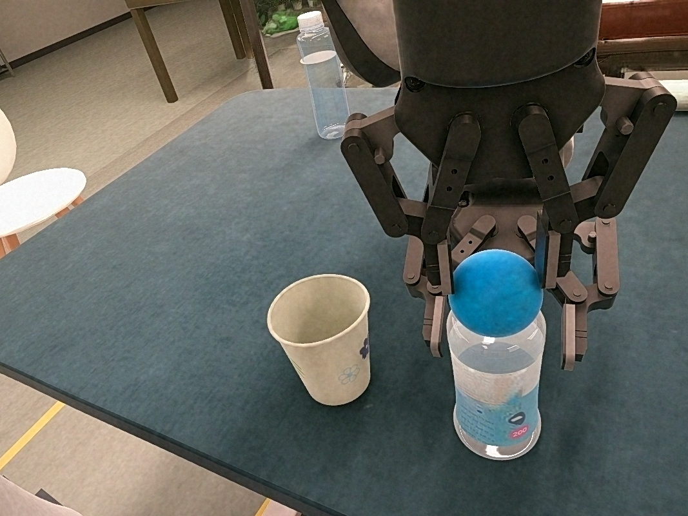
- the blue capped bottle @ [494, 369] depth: 29.0cm
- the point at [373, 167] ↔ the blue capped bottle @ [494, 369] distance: 13.7cm
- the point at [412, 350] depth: 43.5cm
